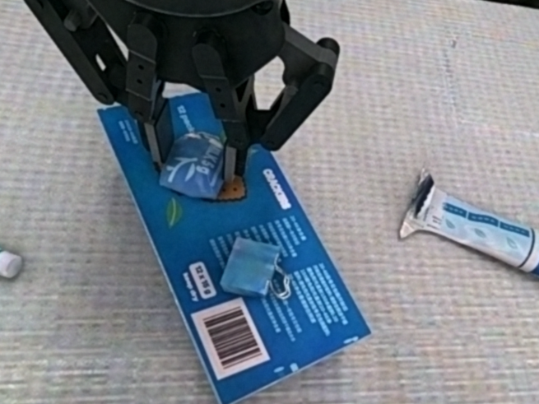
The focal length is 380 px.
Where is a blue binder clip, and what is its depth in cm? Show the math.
Location: (245, 269)
Edges: (227, 263), (287, 275)
Span in pixels = √((287 − 227)² + (275 − 263)²) = 61 px
True span ≈ 3.6 cm
Depth = focal length × true span ÷ span in pixels = 380 × 3.6 ÷ 61 = 22.4 cm
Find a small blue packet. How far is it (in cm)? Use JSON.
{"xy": [182, 169], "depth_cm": 24.2}
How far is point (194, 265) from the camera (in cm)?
22.8
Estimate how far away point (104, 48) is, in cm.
19.7
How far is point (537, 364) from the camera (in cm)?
30.1
